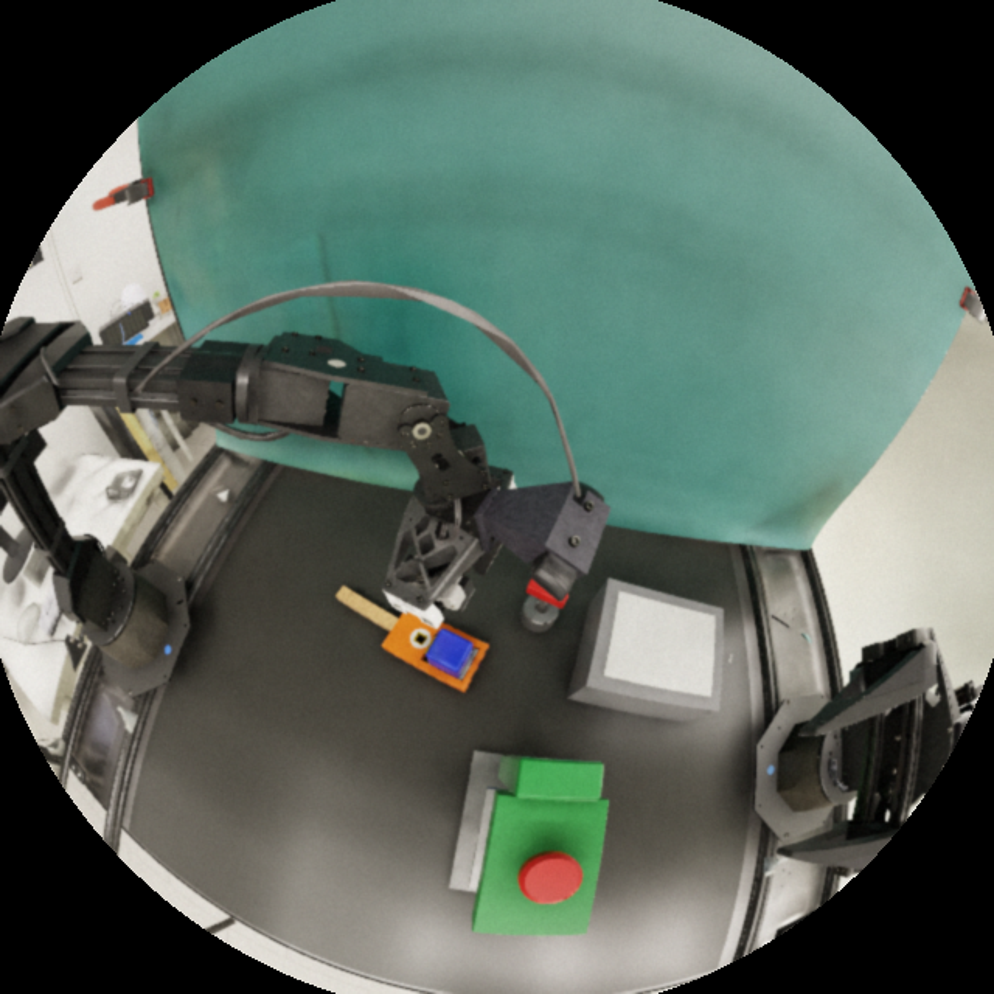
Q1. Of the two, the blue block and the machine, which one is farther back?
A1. the blue block

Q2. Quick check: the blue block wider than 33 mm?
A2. yes

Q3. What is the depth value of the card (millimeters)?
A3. about 324 mm

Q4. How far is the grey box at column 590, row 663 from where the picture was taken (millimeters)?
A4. about 326 mm

